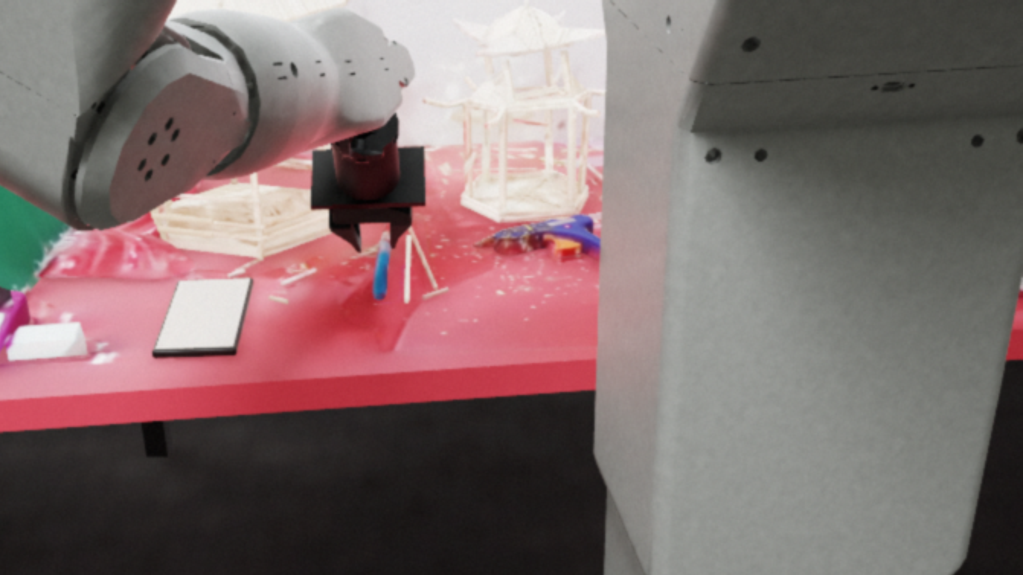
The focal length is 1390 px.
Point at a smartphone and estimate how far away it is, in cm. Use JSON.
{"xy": [203, 302], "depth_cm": 129.1}
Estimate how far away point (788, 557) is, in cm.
76.3
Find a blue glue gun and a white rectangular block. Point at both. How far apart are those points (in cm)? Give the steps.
Blue glue gun: pixel (555, 240), depth ≈ 139.3 cm
White rectangular block: pixel (51, 339), depth ≈ 121.4 cm
Offset across the image ≈ 47.1 cm
Depth offset = 139.3 − 121.4 = 17.9 cm
Straight-line distance = √(offset across the image² + depth offset²) = √(47.1² + 17.9²) = 50.4 cm
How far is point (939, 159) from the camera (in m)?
0.66
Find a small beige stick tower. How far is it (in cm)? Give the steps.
Location: (537, 35)
Edge pixels: (493, 219), (529, 4)
Size in the image = √((529 − 493)² + (219 − 4)²) = 218 px
True size ≈ 22.0 cm
Depth = focal length × true size ÷ size in the image = 1390 × 22.0 ÷ 218 = 140.3 cm
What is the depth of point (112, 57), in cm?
65.5
